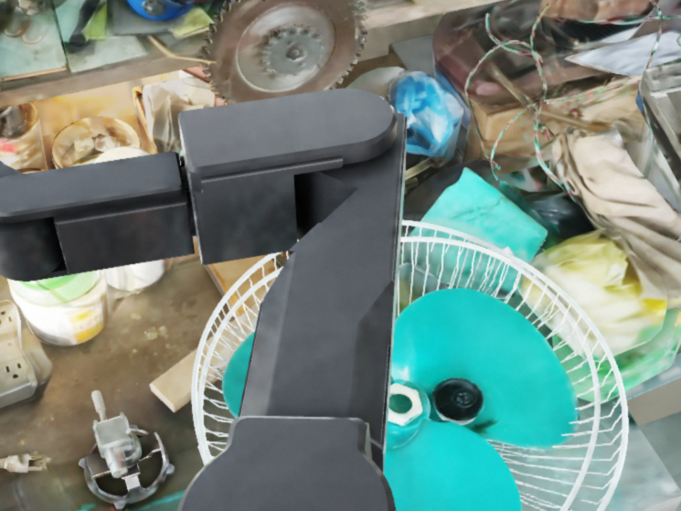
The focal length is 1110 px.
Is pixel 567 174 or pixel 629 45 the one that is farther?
pixel 629 45

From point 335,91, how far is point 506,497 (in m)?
0.43

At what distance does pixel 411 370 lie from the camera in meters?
1.15

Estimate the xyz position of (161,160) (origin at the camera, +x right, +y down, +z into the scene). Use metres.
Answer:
(-0.138, -0.073, 0.855)

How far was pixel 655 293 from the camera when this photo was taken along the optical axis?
126.1cm

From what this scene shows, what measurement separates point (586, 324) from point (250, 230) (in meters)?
0.50

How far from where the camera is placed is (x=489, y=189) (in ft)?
4.26

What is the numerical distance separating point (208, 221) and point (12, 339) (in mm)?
488

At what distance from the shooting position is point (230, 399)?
1.12 m

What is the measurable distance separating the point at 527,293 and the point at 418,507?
11.59 inches

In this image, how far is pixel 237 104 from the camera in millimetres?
871

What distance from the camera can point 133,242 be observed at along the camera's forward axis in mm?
858

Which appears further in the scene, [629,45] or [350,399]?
[629,45]

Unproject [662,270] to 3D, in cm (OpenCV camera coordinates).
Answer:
(37.0, 1.7, 127.5)

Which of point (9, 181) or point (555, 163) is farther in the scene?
point (555, 163)

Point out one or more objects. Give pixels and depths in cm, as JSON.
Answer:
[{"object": "green lid jar", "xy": [96, 303], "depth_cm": 123.8}, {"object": "blue plastic bag", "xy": [422, 100], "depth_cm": 139.3}]

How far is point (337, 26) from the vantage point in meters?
1.12

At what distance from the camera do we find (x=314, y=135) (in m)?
0.84
